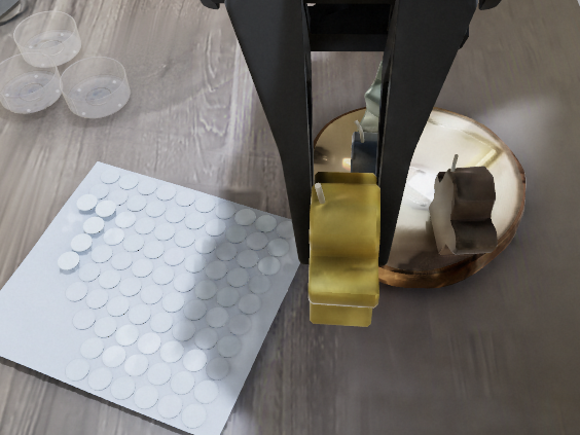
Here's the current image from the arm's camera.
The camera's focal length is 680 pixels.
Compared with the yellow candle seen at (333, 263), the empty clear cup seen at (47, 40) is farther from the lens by 239 mm.
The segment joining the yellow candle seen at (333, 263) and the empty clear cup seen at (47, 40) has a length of 314 mm.
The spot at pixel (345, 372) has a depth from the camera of 286 mm.
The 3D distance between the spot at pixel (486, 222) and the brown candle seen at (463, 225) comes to 10 mm.
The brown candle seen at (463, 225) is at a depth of 273 mm.
